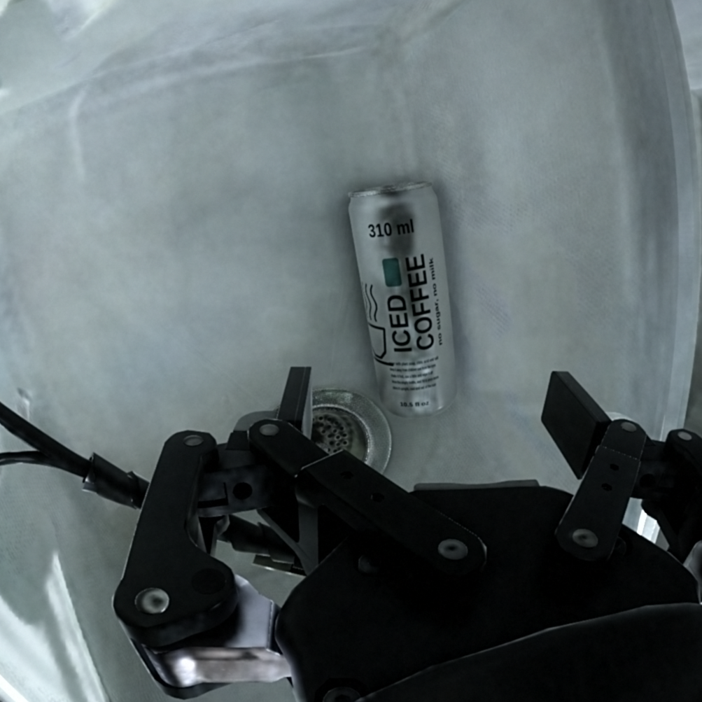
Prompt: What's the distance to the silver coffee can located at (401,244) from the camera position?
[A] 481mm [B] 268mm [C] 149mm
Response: [B]

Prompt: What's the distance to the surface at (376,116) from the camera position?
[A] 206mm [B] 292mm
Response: [B]

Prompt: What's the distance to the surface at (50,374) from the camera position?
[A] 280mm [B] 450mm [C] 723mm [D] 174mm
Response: [A]

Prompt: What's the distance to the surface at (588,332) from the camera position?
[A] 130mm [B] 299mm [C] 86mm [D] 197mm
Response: [D]

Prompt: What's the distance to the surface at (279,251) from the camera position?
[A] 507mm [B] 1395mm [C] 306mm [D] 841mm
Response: [C]

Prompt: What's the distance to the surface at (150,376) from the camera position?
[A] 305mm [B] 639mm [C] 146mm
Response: [A]

